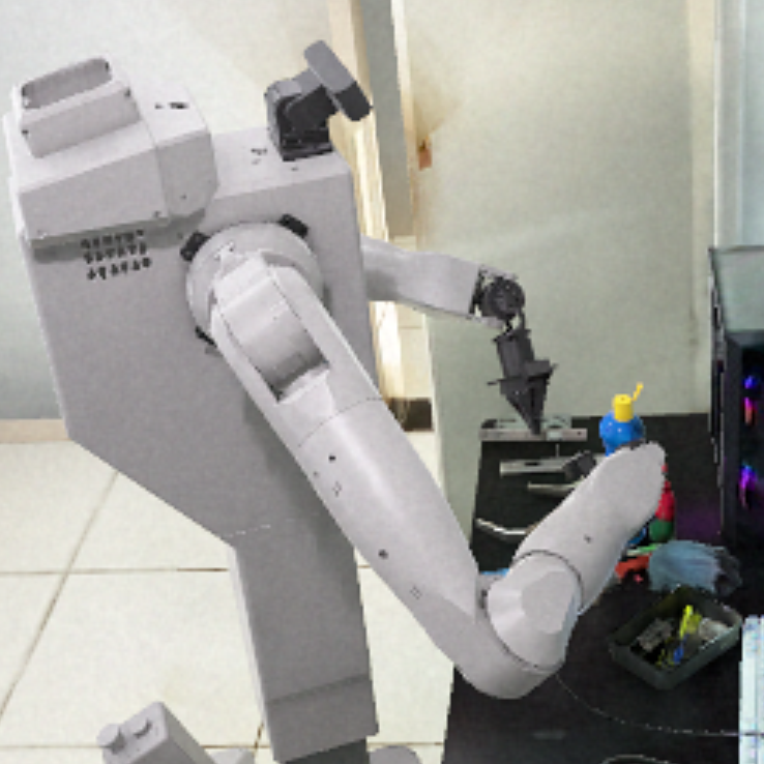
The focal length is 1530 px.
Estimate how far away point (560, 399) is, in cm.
350.7
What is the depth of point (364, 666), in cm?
213.3
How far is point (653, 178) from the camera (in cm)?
345.2
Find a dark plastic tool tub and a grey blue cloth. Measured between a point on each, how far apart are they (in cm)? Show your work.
Dark plastic tool tub: at (672, 604), depth: about 213.2 cm
Grey blue cloth: at (666, 563), depth: about 219.1 cm
Difference across the image: about 4.8 cm
Depth difference = 219.1 - 213.2 = 5.9 cm
Distance = sqrt(difference across the image^2 + depth difference^2) = sqrt(4.8^2 + 5.9^2) = 7.6 cm
